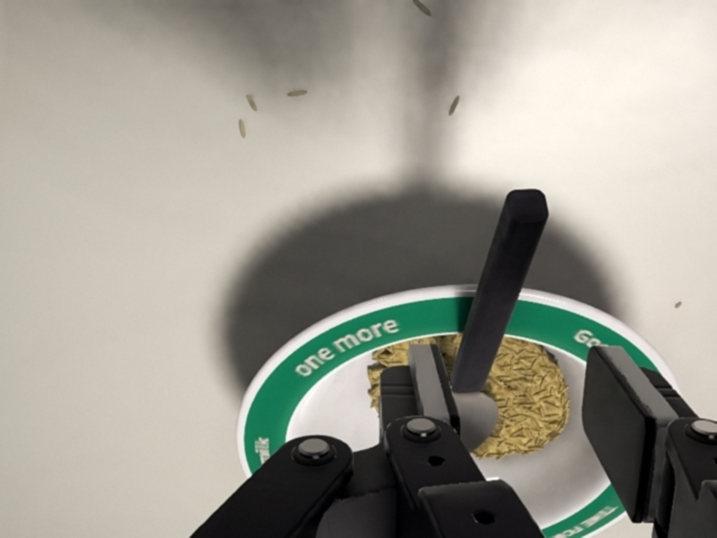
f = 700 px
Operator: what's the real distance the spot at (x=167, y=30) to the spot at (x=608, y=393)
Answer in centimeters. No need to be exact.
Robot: 16 cm
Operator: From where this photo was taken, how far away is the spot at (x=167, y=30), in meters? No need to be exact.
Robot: 0.21 m
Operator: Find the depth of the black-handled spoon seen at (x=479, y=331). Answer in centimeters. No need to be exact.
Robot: 20 cm
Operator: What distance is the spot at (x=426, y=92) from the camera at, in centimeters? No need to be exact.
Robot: 22 cm
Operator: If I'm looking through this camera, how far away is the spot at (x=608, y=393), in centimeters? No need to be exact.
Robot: 15 cm
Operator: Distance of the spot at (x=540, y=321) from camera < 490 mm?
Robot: Yes
